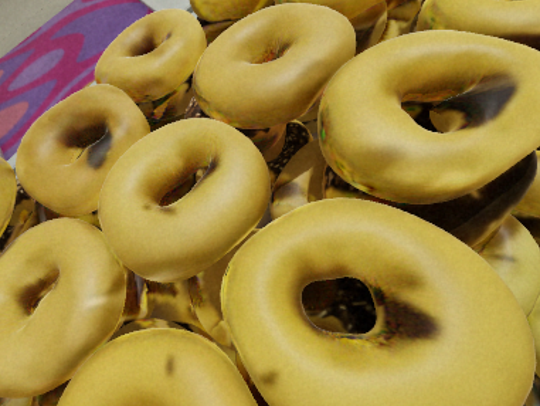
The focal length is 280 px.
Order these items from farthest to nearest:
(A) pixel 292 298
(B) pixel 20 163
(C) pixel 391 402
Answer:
1. (B) pixel 20 163
2. (A) pixel 292 298
3. (C) pixel 391 402

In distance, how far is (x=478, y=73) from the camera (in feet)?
0.40

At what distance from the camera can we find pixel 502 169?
4.25 inches

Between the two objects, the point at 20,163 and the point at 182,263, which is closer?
the point at 182,263

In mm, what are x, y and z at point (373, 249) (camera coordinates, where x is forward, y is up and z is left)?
(94, -15, -28)

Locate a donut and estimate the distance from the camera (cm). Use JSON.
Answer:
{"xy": [454, 389], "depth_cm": 7.2}

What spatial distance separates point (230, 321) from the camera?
8.9 centimetres

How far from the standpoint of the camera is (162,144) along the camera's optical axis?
12.1 cm

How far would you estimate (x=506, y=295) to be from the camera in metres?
0.08

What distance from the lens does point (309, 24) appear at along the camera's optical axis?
0.14m

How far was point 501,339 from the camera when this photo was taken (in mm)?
77

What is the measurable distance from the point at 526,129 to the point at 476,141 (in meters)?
0.01

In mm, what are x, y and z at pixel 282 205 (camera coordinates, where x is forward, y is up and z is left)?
(157, -2, -2)

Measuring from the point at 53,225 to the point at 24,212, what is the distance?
0.355ft

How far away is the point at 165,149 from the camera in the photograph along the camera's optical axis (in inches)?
4.73

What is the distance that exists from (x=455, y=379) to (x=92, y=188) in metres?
0.15

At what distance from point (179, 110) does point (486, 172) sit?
177 millimetres

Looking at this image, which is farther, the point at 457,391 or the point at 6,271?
the point at 6,271
